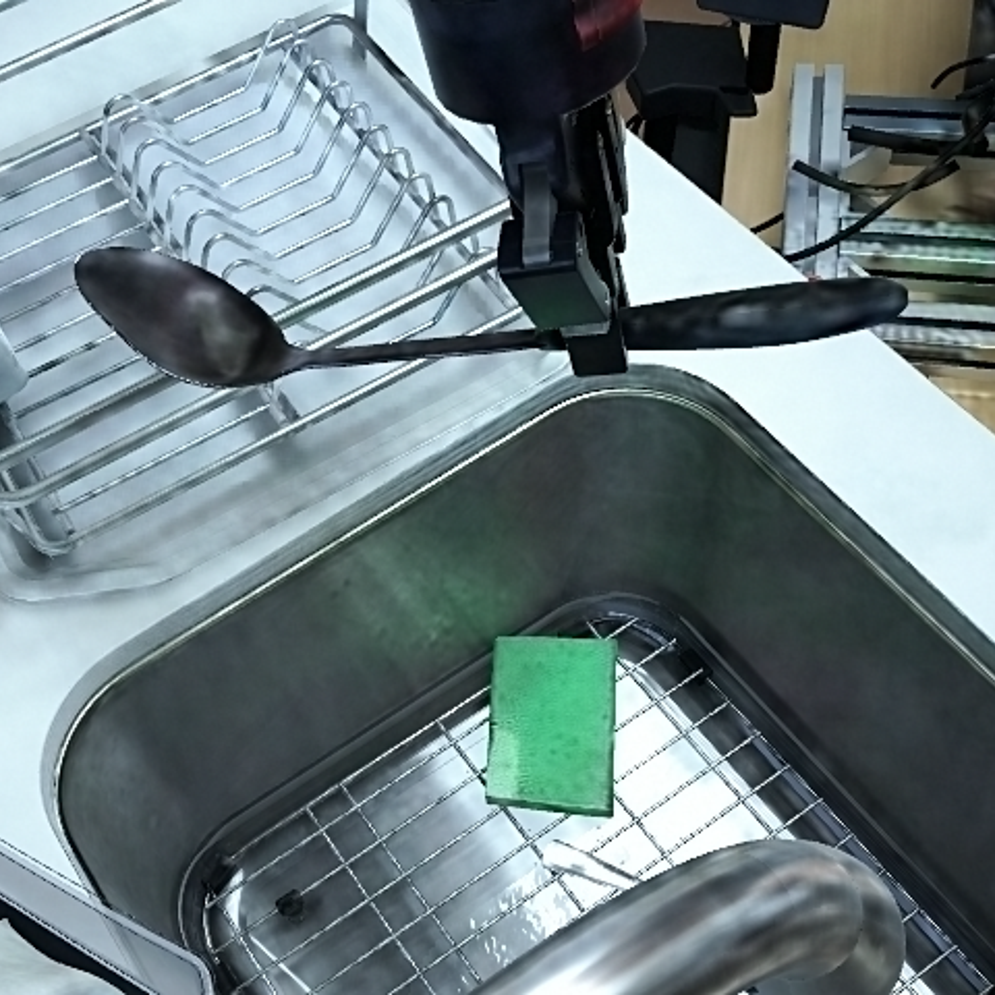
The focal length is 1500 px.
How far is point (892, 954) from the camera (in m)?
0.377
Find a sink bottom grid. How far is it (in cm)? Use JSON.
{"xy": [560, 898], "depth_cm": 90.6}
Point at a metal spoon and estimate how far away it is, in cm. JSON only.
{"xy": [214, 314], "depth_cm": 65.1}
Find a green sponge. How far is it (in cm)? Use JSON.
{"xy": [529, 751], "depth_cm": 92.3}
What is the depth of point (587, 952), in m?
0.280
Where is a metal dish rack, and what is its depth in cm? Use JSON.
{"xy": [467, 224], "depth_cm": 72.2}
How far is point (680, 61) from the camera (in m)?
1.240
